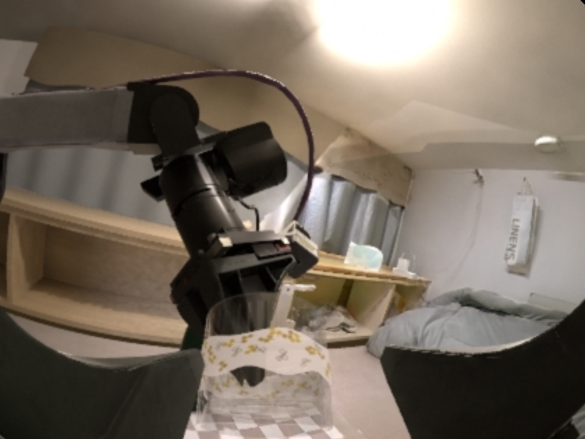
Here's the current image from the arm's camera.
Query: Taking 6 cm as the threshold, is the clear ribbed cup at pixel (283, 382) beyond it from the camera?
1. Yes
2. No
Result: 1
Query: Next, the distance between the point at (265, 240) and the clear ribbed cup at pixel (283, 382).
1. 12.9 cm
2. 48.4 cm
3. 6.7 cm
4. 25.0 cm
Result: 1
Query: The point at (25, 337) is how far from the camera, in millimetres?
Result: 21 mm.
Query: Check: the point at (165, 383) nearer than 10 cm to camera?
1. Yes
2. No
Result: 1
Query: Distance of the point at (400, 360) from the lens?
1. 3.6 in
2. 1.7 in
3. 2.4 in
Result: 1
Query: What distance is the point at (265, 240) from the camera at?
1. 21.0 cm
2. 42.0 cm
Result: 1
